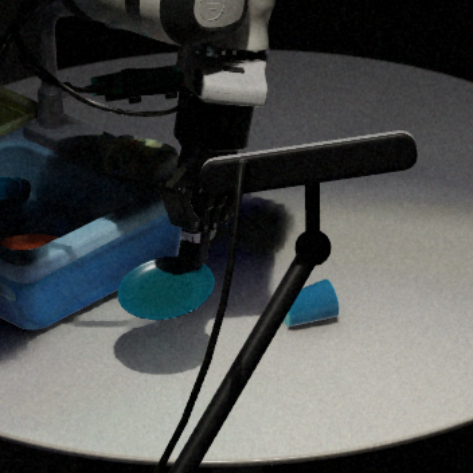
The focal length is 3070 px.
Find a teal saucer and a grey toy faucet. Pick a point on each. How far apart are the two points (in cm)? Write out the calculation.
Teal saucer: pixel (152, 288), depth ≈ 304.5 cm
Grey toy faucet: pixel (67, 144), depth ≈ 322.4 cm
Difference across the image ≈ 18.7 cm
Depth difference = 322.4 − 304.5 = 17.9 cm
Total distance = √(difference across the image² + depth difference²) = √(18.7² + 17.9²) = 25.9 cm
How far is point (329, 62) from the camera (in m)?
3.644
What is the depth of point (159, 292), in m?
3.038
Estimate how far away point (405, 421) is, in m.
2.970
